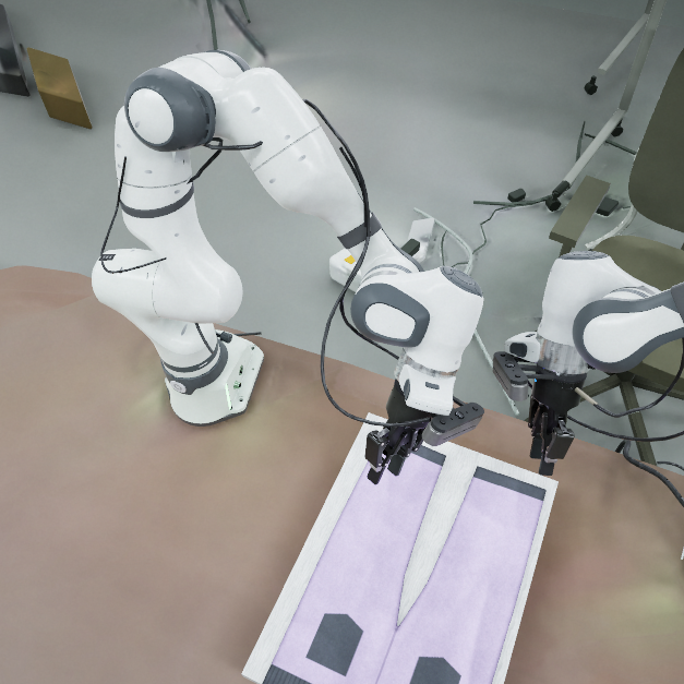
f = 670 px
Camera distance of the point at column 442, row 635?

1.016 m

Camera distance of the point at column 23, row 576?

1.185 m

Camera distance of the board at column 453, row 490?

1.163 m

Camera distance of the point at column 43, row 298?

1.585 m

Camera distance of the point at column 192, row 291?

1.056 m

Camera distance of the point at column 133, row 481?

1.290 m

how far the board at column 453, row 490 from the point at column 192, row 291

0.558 m

